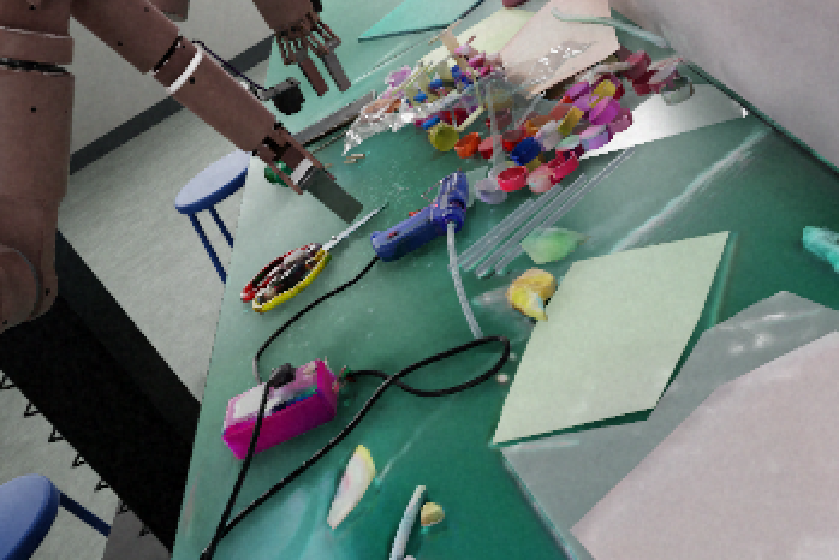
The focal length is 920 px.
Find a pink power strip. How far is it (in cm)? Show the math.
Position in the image: (299, 412)
Edges: (290, 382), (311, 429)
Size in the image = sqrt((311 - 290)**2 + (429 - 382)**2) = 51 px
Actual size ~ 4.5 cm
Depth = focal length * actual size / size in the image = 920 * 4.5 / 51 = 81.2 cm
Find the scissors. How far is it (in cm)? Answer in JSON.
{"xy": [282, 280], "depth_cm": 104.6}
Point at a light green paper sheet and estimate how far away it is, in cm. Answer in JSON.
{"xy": [614, 371], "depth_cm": 64.6}
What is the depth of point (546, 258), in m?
0.813
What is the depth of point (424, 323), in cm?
83.9
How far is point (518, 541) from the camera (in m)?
0.570
